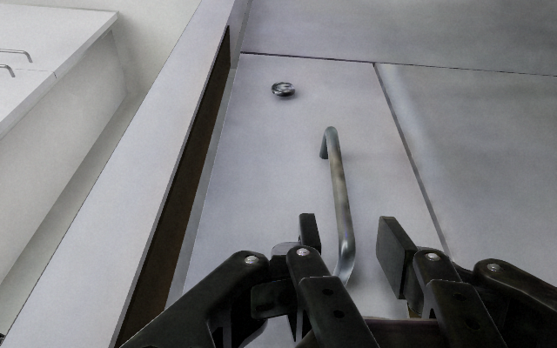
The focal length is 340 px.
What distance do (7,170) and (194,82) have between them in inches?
29.69

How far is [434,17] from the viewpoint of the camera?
0.487m

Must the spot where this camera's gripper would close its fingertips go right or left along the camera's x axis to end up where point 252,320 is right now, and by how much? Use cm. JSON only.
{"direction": "left", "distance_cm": 4.1}

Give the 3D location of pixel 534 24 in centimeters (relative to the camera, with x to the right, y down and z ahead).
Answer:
(37.2, -21.7, 49.5)

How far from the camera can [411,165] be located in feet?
0.813

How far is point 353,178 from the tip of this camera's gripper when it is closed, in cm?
7.3

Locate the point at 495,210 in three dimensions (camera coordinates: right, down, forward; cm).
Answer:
(14.0, 2.4, 22.0)

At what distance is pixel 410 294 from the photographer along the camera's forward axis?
0.414 ft

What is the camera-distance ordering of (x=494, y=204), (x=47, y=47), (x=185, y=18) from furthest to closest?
(x=185, y=18) > (x=47, y=47) > (x=494, y=204)

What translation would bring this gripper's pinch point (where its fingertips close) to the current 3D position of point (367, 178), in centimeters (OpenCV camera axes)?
(2.9, -2.5, 6.6)

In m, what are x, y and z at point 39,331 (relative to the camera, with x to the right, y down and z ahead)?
(-0.087, 0.058, 0.124)

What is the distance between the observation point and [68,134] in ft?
3.264

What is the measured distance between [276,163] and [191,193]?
0.062 m

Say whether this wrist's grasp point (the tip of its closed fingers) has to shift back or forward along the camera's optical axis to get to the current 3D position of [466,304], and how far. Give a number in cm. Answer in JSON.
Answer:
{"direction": "back", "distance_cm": 8.0}

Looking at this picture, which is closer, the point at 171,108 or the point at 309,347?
the point at 309,347

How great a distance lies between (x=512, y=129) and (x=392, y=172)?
0.134 metres

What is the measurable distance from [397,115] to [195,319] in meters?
0.257

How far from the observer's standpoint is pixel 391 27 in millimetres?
447

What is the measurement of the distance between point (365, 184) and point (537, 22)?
1.586ft

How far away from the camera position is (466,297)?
0.298ft

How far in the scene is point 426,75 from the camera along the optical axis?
0.353m

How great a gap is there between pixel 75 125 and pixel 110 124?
0.198 m

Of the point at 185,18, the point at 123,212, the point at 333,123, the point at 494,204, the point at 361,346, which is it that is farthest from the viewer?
the point at 185,18

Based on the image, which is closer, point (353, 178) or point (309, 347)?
point (309, 347)

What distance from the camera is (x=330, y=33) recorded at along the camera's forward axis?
1.370 ft

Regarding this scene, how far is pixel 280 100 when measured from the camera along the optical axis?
300mm

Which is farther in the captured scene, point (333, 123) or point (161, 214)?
point (333, 123)
